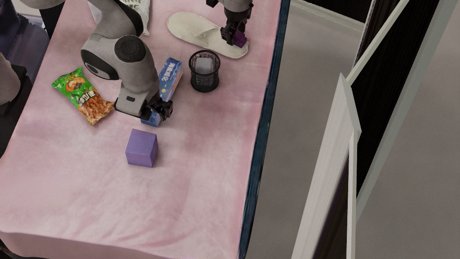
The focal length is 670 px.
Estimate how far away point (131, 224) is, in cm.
176.5
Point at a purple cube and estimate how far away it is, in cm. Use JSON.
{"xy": [142, 143], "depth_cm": 180.7}
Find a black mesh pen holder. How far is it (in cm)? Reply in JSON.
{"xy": [194, 79], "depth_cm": 194.4}
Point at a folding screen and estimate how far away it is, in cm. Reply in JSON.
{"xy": [360, 102], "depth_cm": 100.1}
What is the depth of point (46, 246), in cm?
181.5
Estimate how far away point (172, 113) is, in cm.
193.8
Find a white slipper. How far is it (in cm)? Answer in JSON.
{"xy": [196, 32], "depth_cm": 204.5}
